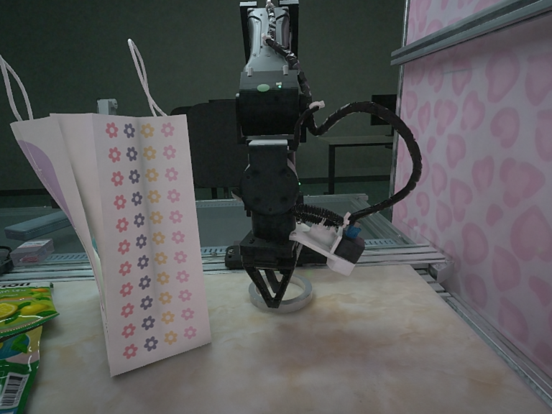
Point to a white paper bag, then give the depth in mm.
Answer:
(107, 174), 315 mm

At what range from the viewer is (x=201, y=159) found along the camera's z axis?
2.157 meters

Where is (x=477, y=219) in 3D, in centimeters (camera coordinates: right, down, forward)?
(33.2, 2.1, 53.3)

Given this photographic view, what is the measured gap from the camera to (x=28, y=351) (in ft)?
1.228

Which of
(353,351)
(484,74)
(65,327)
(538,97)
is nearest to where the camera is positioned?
(353,351)

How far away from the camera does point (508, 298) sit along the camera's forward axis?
1.538 ft

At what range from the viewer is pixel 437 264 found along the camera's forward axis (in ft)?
1.884

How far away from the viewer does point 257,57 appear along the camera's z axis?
40.6 cm

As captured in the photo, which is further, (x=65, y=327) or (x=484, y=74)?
(x=484, y=74)

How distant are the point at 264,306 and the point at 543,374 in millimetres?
350

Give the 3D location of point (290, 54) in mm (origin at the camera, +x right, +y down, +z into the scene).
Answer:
(18, -187, 396)

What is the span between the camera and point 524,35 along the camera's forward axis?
42.7 cm

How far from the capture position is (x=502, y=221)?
0.478m

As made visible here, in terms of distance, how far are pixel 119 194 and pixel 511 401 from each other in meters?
0.433

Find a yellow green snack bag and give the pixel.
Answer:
[34, 303]

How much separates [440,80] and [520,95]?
0.210 m

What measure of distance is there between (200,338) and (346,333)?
0.184 metres

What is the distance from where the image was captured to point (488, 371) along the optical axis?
0.347m

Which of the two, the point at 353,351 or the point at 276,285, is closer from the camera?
the point at 353,351
